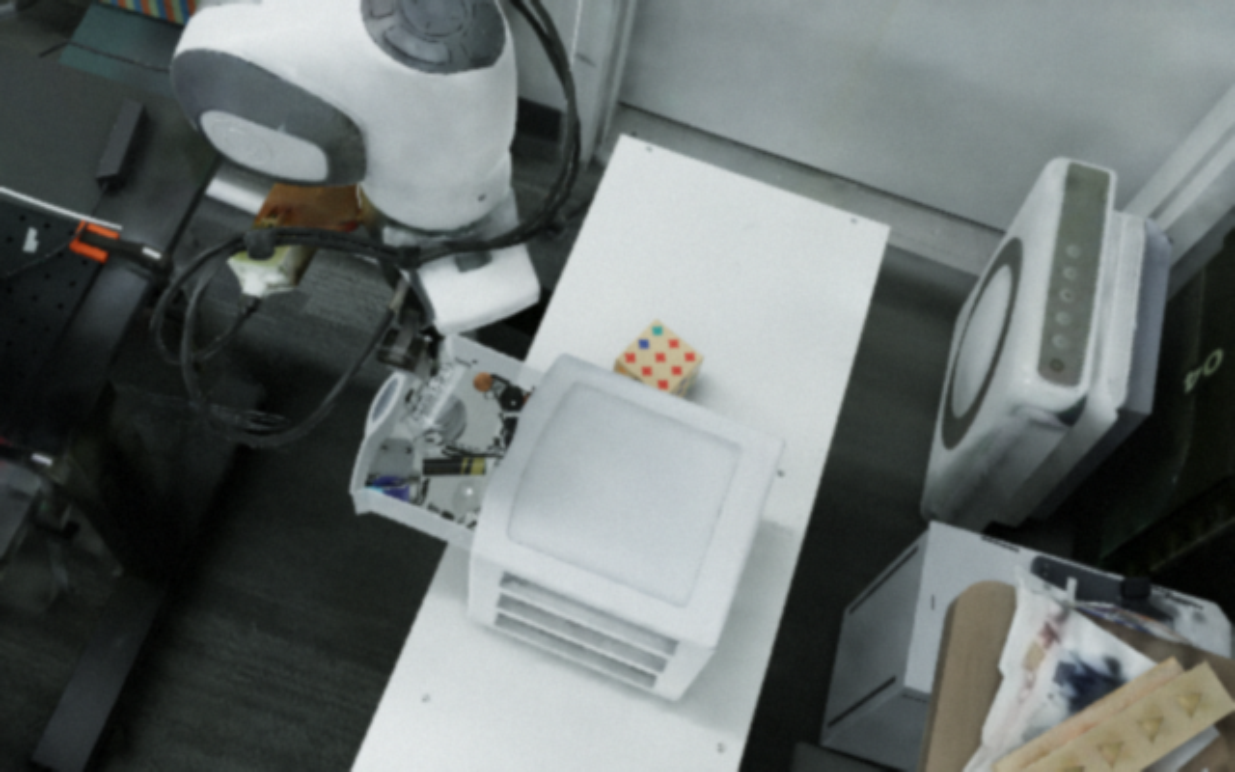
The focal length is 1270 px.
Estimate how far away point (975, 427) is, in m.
1.822
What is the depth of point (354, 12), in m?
0.607
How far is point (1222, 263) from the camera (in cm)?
185.0
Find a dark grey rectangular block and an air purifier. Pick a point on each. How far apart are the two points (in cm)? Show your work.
Dark grey rectangular block: pixel (116, 151), depth ~ 126.1 cm
Air purifier: pixel (1070, 386), depth ~ 165.6 cm
Difference in the image plane ~ 111.4 cm
Depth difference = 165.6 - 126.1 = 39.5 cm
Straight-line distance = sqrt(difference in the image plane**2 + depth difference**2) = sqrt(111.4**2 + 39.5**2) = 118.2 cm
